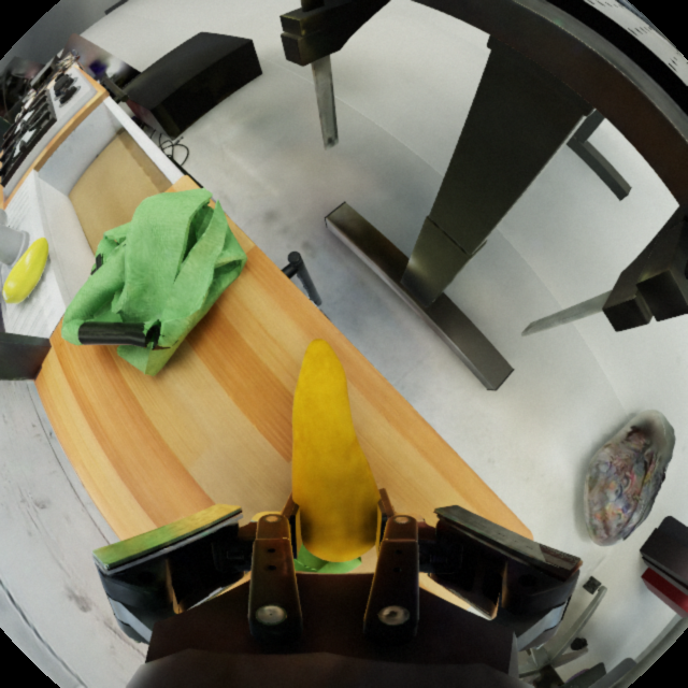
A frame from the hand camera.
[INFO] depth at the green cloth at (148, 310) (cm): 16
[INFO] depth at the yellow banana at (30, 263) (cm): 18
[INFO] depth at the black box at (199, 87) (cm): 76
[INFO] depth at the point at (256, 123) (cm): 86
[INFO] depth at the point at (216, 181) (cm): 84
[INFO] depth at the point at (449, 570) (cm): 9
